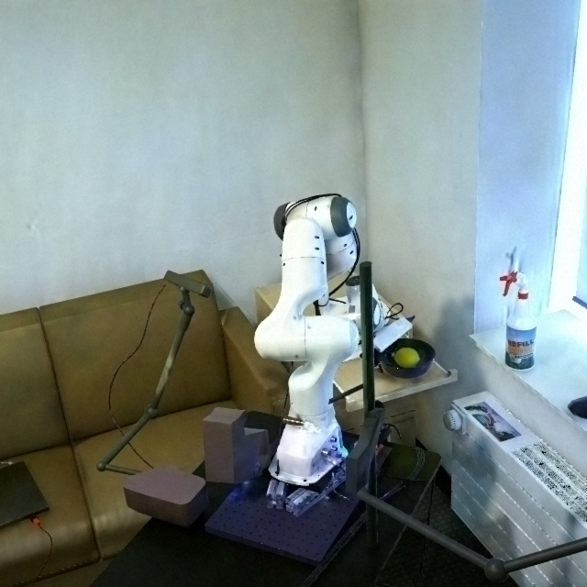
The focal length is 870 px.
Seen from the camera, of the angular block at <225, 448> and the yellow lemon at <408, 356> the further one is the yellow lemon.
Out of the rounded block at <179, 504> and the spray bottle at <524, 343>, the one further from the camera is the spray bottle.
From the camera's viewpoint, the closer of the spot at pixel <323, 442> and the spot at pixel <581, 252> is the spot at pixel <323, 442>.
The vector from the angular block at <225, 448> to the yellow lemon at <408, 356> has a length of 0.86 meters.
Of the two, the spot at pixel <484, 432> and the spot at pixel <246, 155>, the one nearest the camera is the spot at pixel <484, 432>.
In camera coordinates, the spot at pixel <292, 160> has a depth of 3.21 meters.
The distance from the camera to the spot at pixel <455, 35> is 2.52 meters.
The scene depth at the spot at pixel <465, 184> is 2.66 meters.
